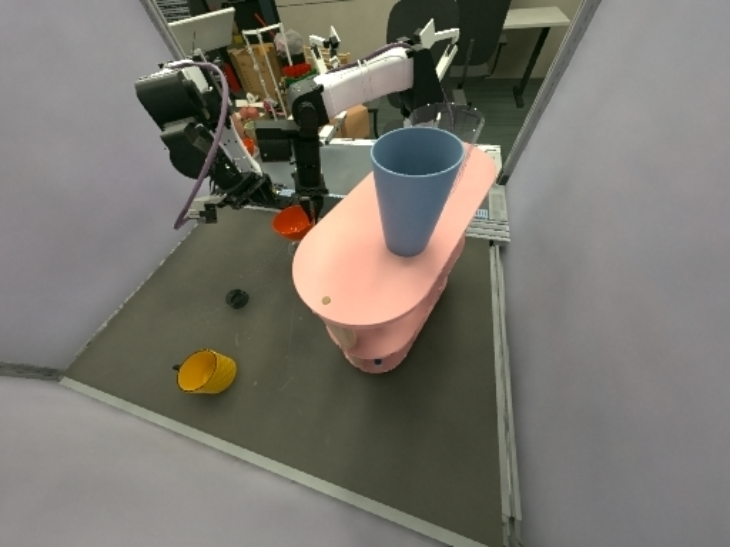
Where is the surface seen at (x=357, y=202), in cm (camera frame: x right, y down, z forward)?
(-1.2, -10.8, 33.2)

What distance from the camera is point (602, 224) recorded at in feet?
1.187

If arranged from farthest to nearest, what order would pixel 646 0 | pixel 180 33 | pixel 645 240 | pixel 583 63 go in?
pixel 180 33
pixel 583 63
pixel 646 0
pixel 645 240

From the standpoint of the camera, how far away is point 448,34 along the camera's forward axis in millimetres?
928

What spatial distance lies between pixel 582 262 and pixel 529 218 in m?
0.273

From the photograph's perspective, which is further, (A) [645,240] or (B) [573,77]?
(B) [573,77]

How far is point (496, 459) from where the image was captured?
43.2 cm

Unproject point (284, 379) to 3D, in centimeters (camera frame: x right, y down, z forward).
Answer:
(-20.2, 26.6, 54.4)

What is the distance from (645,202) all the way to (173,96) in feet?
2.378

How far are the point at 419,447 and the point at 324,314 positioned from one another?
0.414 m

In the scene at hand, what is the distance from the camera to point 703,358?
0.212 meters

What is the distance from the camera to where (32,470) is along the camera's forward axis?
0.869 feet

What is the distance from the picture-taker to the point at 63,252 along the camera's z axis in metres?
0.613

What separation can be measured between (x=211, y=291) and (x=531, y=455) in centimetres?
92.1

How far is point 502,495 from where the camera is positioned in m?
0.419

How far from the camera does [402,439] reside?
18.14 inches

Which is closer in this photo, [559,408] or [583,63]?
[559,408]
